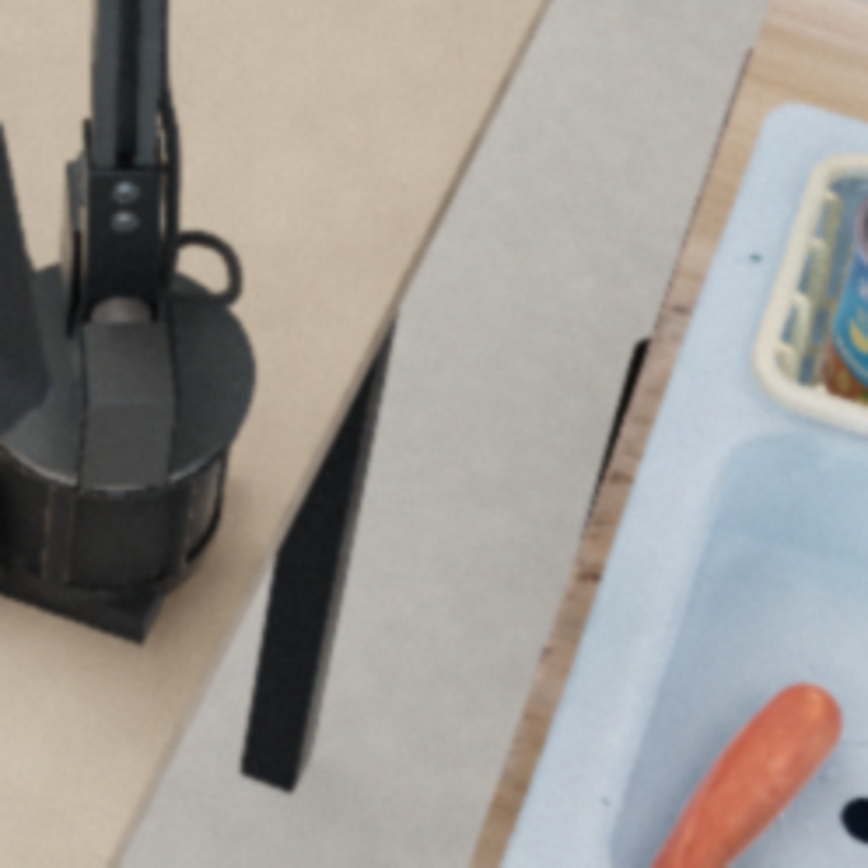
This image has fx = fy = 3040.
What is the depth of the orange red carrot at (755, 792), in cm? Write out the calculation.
Actual size ≈ 2.7 cm
Endpoints: (715, 759), (780, 813)
Size in pixels = sqrt((780 - 715)^2 + (813 - 759)^2) = 85 px
Distance from the camera = focal length * actual size / size in pixels = 3040 * 2.7 / 85 = 96.6 cm
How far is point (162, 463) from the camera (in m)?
1.013
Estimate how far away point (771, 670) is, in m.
1.050
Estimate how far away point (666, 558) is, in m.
1.003
